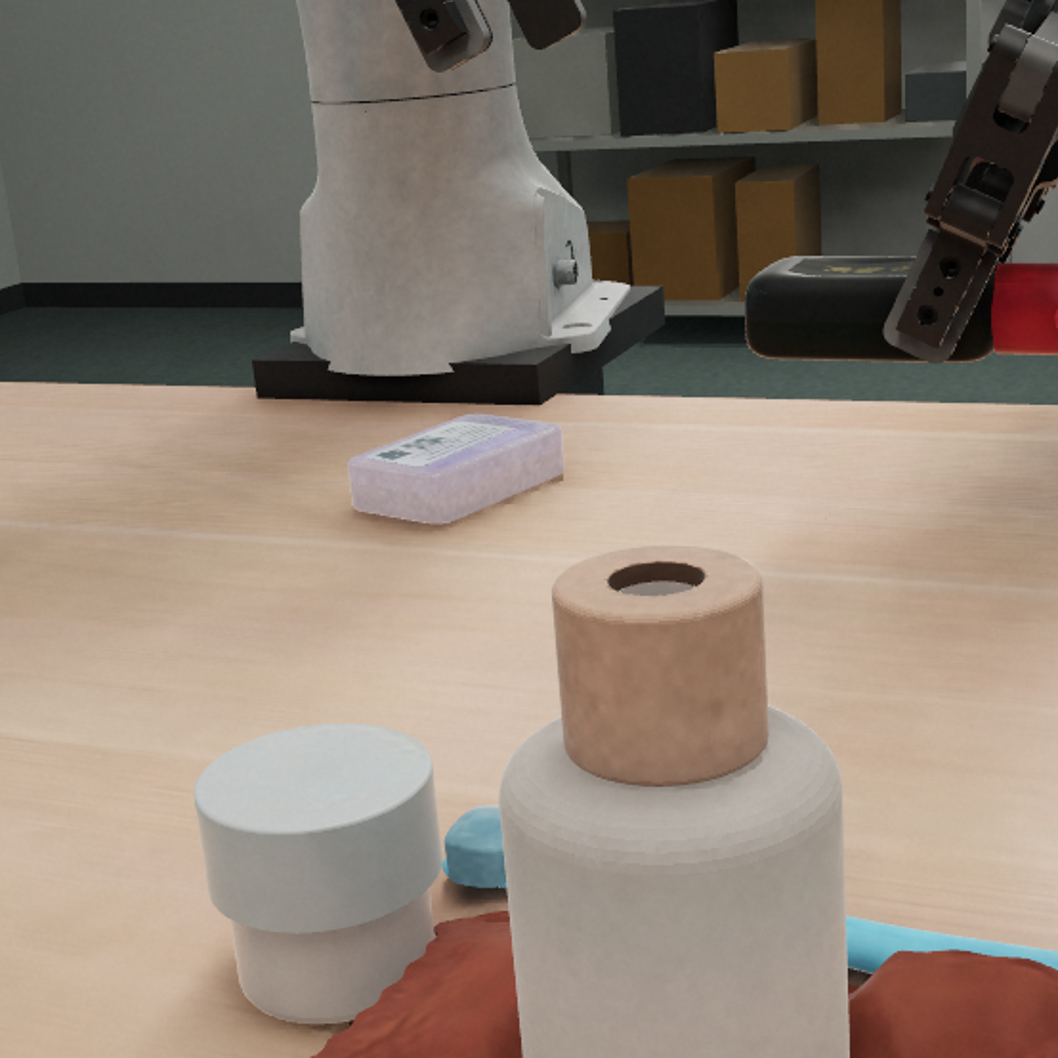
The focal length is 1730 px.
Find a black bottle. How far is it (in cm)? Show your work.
Position in the image: (808, 304)
Edges: (744, 309), (891, 309)
Apparent size = 891 - 744 = 147 px
Real size ~ 4.7 cm
Distance = focal length * real size / apparent size = 1730 * 4.7 / 147 = 55.3 cm
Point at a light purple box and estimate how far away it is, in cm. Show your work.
Position in the image: (459, 487)
Edges: (353, 507), (561, 429)
Apparent size = sqrt((561 - 353)**2 + (507 - 429)**2) = 222 px
Real size ~ 9.8 cm
Distance = focal length * real size / apparent size = 1730 * 9.8 / 222 = 76.4 cm
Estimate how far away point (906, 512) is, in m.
0.679
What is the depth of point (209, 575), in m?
0.676
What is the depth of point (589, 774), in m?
0.306
